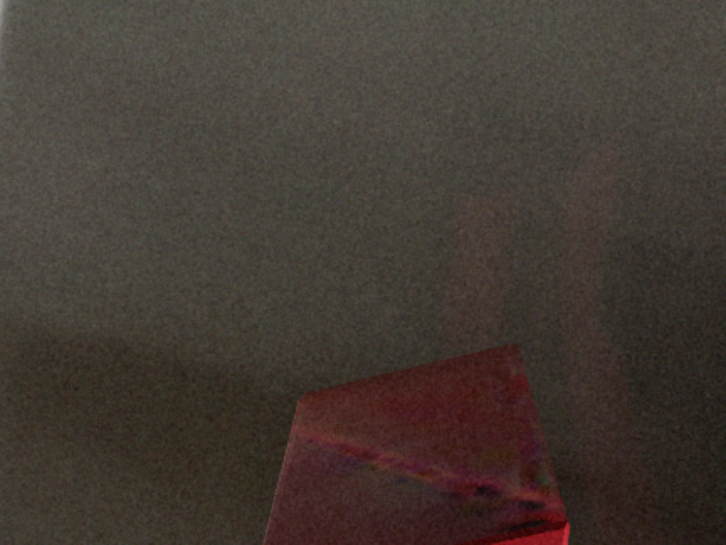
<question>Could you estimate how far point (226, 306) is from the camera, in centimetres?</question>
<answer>~18.4 cm.</answer>
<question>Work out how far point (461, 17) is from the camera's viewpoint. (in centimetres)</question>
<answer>~16.7 cm.</answer>
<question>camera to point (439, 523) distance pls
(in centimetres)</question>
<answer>~9.1 cm.</answer>
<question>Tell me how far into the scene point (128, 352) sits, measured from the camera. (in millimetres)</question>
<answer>~189 mm.</answer>
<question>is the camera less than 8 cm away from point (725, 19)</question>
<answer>Nope.</answer>
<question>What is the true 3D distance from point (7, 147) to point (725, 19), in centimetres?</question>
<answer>~10.0 cm.</answer>
